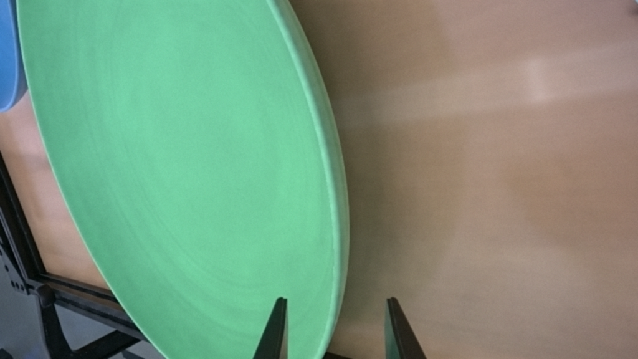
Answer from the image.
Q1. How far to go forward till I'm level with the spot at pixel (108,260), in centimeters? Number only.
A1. 16.9

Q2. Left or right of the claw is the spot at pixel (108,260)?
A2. left

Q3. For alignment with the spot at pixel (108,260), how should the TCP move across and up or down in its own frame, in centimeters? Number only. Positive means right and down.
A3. -13.9, 9.2

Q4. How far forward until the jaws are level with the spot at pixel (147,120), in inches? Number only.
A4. 6.8

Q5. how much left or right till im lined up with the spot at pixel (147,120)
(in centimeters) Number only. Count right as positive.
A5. -10.3

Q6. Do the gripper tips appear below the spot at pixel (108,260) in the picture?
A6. yes

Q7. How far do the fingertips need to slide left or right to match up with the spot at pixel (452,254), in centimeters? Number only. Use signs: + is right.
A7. 4.2

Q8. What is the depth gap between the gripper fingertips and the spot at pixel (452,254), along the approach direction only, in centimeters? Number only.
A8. 3.6

